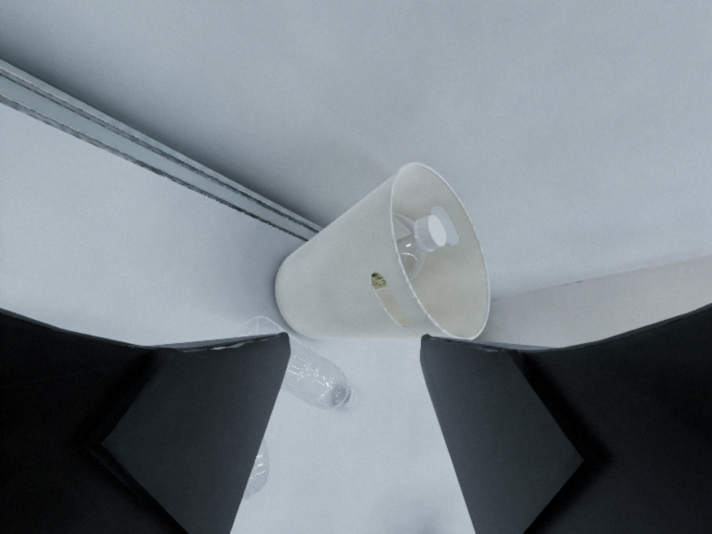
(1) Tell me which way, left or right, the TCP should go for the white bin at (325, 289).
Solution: The answer is left.
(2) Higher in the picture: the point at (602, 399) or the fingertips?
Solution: In the picture, the fingertips appear higher than the point at (602, 399).
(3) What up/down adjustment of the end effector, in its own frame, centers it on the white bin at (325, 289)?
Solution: Shift 8.5 centimeters down.
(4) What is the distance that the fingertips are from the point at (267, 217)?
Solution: Around 37.1 centimeters to the point at (267, 217).
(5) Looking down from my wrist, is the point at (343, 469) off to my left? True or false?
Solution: True.
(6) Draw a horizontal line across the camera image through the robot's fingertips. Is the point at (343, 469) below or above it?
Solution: In the camera image, the point at (343, 469) is below the robot's fingertips.
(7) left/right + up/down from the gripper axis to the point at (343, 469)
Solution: It's 1.8 centimeters left and 38.2 centimeters down in the gripper's frame.
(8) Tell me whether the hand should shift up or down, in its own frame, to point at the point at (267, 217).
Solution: For pointing at the point at (267, 217), the required vertical shift in gripper coordinates is down.
